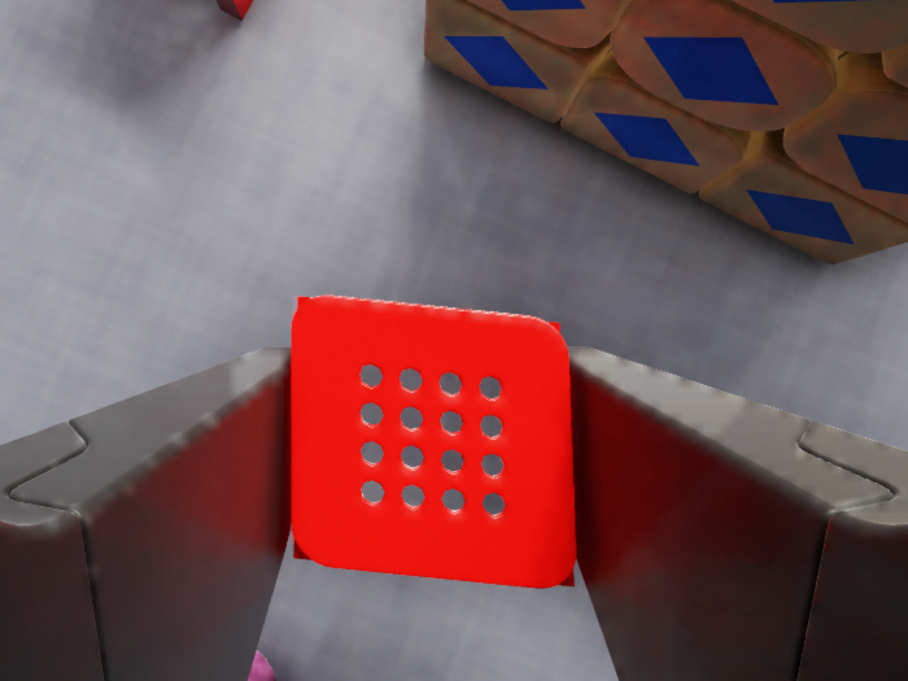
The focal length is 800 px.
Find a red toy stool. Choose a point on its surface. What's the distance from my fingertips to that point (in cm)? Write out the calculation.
Where the fingertips would meet: at (410, 394), depth ≈ 9.4 cm
Red toy stool: at (337, 398), depth ≈ 7.6 cm
Ahead = object depth − fingertip depth = 7.6 − 9.4 = -1.8 cm
Right of the fingertips ≈ -0.7 cm
Down from the fingertips ≈ -0.1 cm
Straight-line distance = √(ahead² + right² + down²) = √((-1.8)² + (-0.7)² + (-0.1)²) = 1.9 cm
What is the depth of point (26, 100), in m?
0.152
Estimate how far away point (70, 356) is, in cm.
14.8
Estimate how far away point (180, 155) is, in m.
0.151
